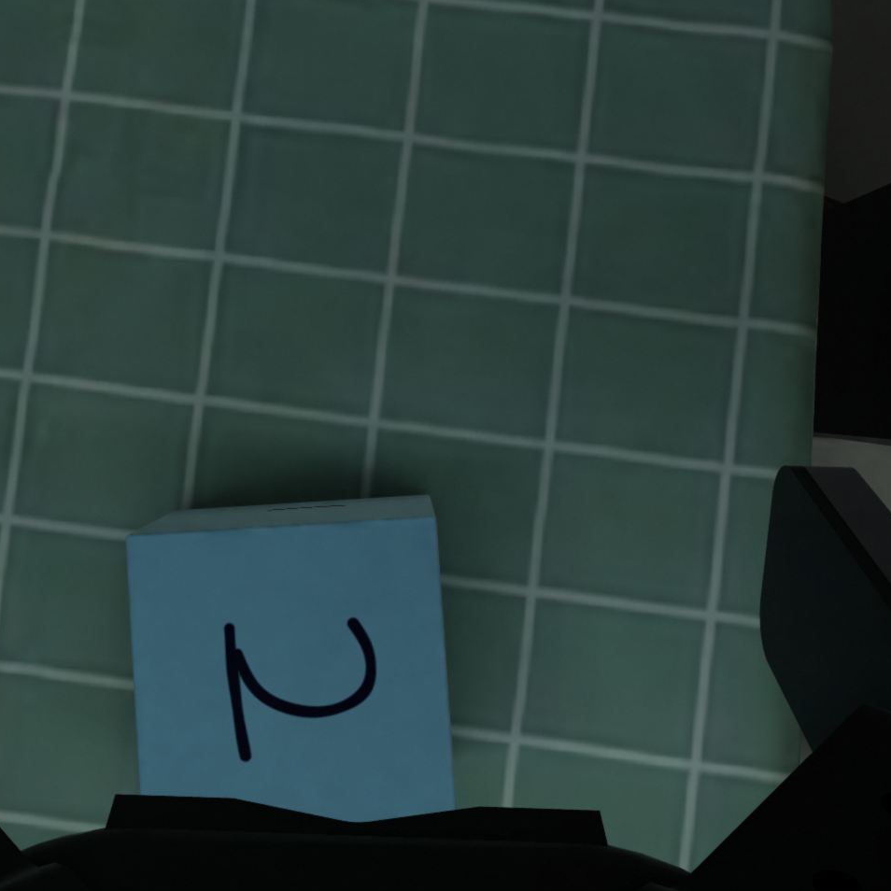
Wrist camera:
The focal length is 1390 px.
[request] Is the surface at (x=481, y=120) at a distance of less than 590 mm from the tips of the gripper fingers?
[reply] yes
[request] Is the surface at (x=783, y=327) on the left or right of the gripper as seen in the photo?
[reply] It's right for the surface at (x=783, y=327).
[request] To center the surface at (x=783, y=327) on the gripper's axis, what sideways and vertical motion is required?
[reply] It's 108 mm right and 44 mm down in the gripper's frame.
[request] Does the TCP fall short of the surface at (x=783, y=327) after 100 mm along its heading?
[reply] yes
